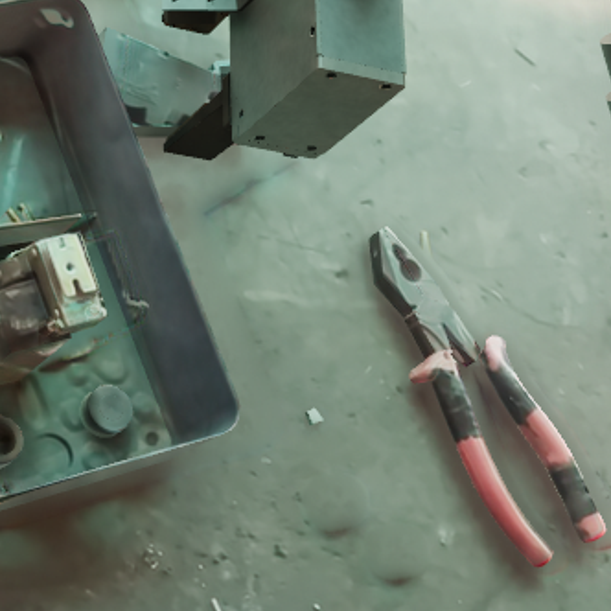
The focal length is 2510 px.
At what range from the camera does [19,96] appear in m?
1.212

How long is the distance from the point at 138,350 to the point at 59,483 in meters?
0.121

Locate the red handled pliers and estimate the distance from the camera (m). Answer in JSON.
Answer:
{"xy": [387, 267], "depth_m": 1.271}

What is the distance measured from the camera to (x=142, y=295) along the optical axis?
46.77 inches

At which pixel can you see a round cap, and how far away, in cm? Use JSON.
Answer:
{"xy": [116, 405], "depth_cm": 116.6}

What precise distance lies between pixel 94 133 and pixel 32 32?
60 mm

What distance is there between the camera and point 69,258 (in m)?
1.104

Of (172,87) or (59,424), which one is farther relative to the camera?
(172,87)

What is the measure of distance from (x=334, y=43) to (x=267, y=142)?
7.6 centimetres

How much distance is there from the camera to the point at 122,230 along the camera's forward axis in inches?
46.88

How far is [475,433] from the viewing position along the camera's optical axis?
1.256 meters

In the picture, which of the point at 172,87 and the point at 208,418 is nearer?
the point at 208,418

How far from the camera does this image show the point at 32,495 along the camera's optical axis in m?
1.110

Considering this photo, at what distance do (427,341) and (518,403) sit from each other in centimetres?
5.7

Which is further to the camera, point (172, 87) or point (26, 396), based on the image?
point (172, 87)

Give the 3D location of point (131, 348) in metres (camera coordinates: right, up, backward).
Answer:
(-0.083, -0.021, -1.194)

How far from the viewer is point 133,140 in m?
1.169

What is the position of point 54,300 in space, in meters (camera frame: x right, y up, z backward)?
(-0.110, 0.002, -1.102)

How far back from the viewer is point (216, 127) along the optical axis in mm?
1195
